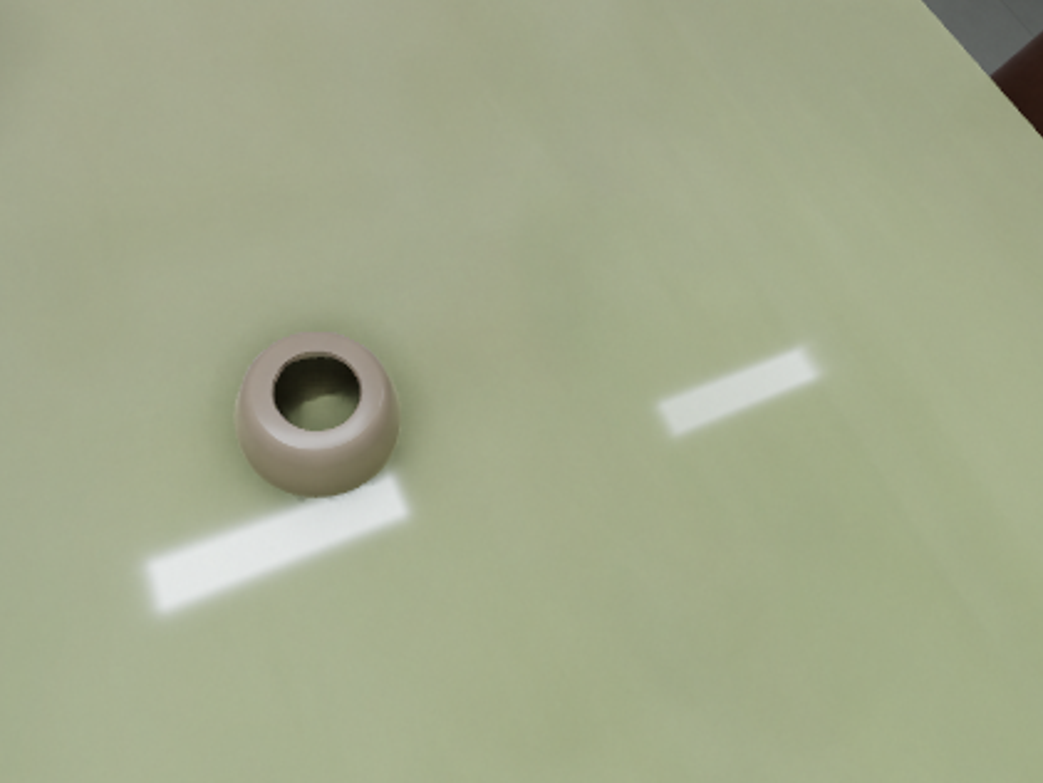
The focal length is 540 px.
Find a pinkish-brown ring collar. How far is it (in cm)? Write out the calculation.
Position in the image: (343, 469)
Edge pixels: (232, 415), (400, 415)
Size in pixels = 400 − 232 = 168 px
Physical size ≈ 3.5 cm
Distance = focal length × physical size ÷ size in pixels = 540 × 3.5 ÷ 168 = 11.2 cm
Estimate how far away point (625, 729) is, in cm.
11.9
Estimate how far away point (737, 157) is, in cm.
19.4
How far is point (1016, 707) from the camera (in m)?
0.14
